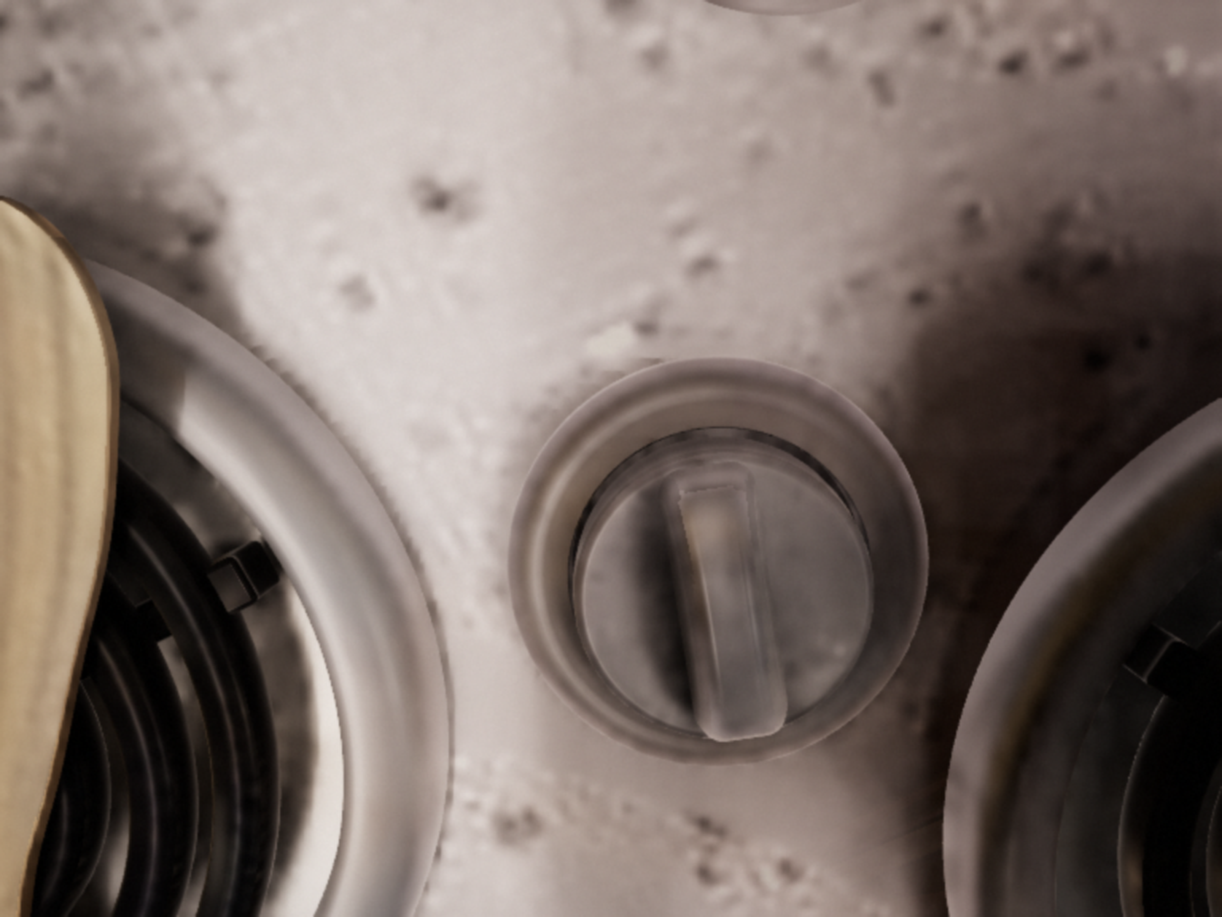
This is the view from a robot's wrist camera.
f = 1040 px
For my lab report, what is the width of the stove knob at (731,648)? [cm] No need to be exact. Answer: About 4 centimeters
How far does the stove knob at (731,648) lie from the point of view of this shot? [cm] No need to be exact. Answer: About 11 centimeters
